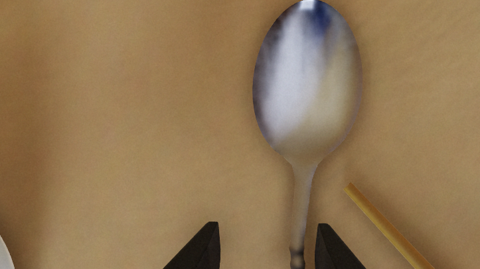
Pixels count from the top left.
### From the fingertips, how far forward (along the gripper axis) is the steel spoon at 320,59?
Approx. 4.6 cm

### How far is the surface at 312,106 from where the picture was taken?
Approx. 13.1 cm

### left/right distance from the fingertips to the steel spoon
1.8 cm to the right

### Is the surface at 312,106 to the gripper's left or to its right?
Right

